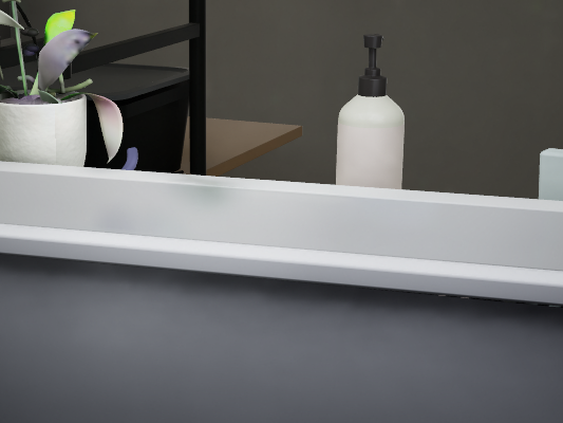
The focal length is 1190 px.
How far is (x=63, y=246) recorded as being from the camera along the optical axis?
1.099 meters

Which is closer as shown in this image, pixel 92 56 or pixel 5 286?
pixel 5 286

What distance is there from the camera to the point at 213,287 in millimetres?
1084

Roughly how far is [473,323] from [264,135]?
210.5cm

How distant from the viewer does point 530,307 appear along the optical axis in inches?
39.90

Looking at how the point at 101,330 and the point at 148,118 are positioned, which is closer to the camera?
the point at 101,330

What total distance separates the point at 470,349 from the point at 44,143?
17.98 inches

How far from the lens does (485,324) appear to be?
3.371 feet

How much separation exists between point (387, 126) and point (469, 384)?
246 mm

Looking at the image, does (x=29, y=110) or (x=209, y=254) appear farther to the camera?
(x=29, y=110)

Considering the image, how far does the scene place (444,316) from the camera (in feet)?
3.397

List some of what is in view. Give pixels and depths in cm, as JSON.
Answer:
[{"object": "potted plant", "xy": [47, 125], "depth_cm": 115.7}, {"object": "soap pump bottle", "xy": [375, 139], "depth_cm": 109.7}]

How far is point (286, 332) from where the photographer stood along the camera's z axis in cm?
107.7

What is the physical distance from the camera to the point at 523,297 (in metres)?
0.999

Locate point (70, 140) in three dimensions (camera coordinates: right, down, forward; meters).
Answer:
(-0.209, -0.071, 1.177)

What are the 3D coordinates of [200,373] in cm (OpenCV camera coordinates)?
(-7.6, 15.2, 111.0)

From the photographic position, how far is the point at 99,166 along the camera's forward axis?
2475 mm

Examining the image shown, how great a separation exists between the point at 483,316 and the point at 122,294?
13.18 inches
